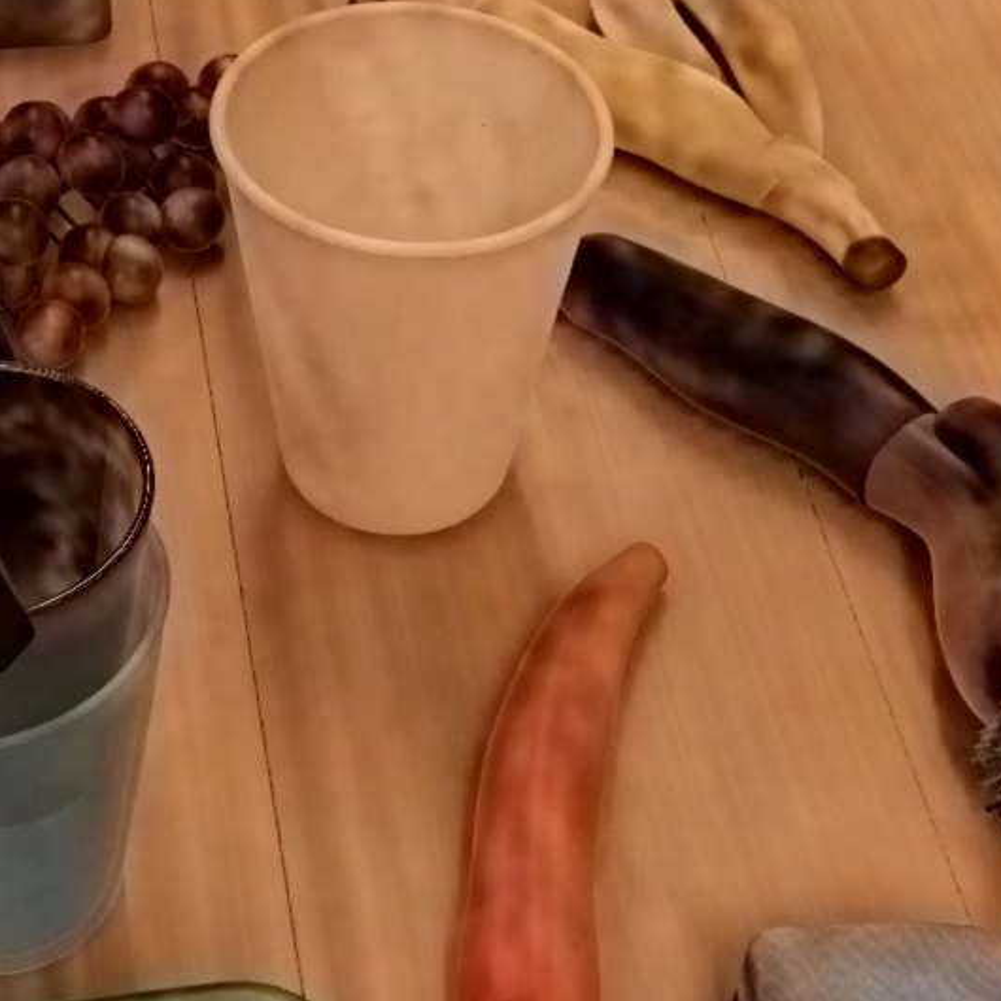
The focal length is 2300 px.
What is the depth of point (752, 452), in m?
0.611
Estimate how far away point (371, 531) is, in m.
0.581
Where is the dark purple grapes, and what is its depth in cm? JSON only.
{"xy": [97, 150], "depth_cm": 63.0}
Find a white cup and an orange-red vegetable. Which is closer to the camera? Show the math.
White cup: pixel (393, 401), depth ≈ 53.5 cm
Orange-red vegetable: pixel (544, 935), depth ≈ 47.0 cm
Depths: 47.0 < 53.5
Closer to the camera: orange-red vegetable
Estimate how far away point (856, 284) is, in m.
0.659
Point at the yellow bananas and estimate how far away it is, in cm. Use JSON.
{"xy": [697, 125], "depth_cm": 66.9}
